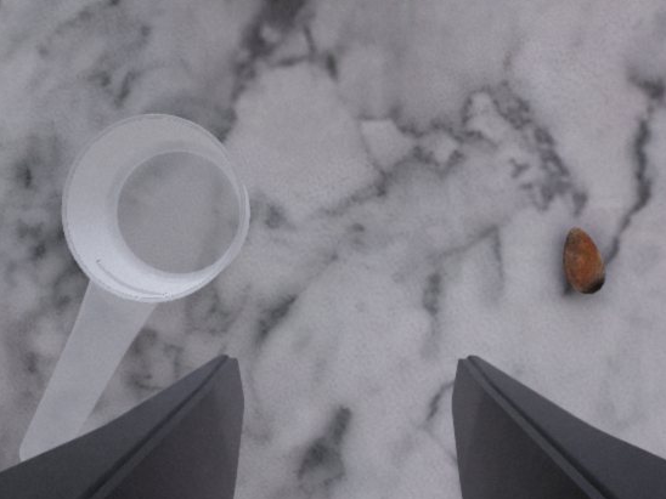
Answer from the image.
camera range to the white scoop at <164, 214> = 24 centimeters.
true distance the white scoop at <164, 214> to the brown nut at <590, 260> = 14 centimeters.
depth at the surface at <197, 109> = 24 centimeters.
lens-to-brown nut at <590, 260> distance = 24 centimeters.
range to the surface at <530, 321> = 25 centimeters.
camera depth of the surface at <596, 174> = 25 centimeters.
